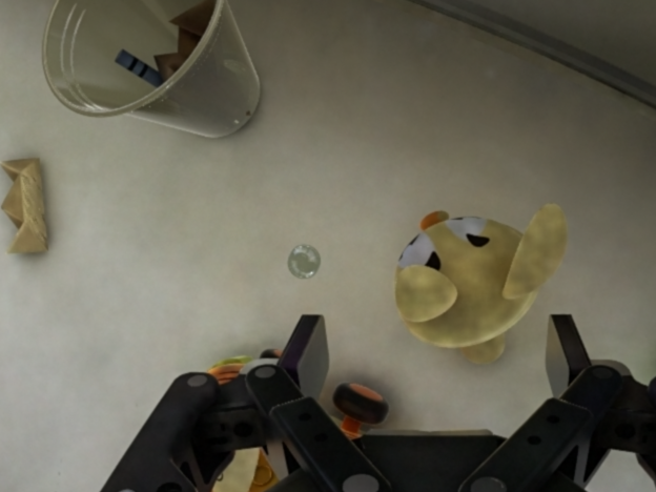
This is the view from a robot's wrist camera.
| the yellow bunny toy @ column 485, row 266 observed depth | 19.2 centimetres. |
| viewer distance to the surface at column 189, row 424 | 13.9 centimetres. |
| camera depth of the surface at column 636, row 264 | 26.9 centimetres. |
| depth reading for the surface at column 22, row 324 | 35.3 centimetres. |
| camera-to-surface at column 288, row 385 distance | 15.0 centimetres. |
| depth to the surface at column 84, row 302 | 34.1 centimetres. |
